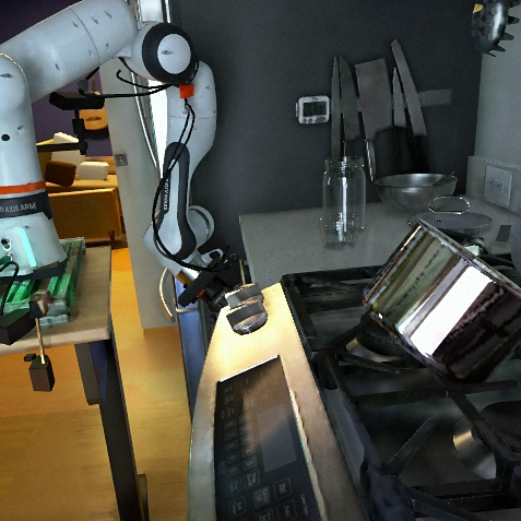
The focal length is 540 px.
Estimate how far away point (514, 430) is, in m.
0.51
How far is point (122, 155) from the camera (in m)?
2.71
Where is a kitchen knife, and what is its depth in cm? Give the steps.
Location: (398, 141)
Edges: (393, 78), (405, 173)
Apparent size = sqrt((405 - 393)^2 + (173 - 78)^2) = 96 px
Real size ≈ 24.0 cm
Depth = focal length * real size / apparent size = 540 * 24.0 / 96 = 135.0 cm
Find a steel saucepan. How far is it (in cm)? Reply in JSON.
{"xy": [494, 319], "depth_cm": 47.9}
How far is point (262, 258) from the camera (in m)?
1.10
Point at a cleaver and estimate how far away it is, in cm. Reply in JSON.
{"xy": [374, 83], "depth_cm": 137.5}
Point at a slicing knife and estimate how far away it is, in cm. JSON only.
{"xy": [418, 149], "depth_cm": 142.9}
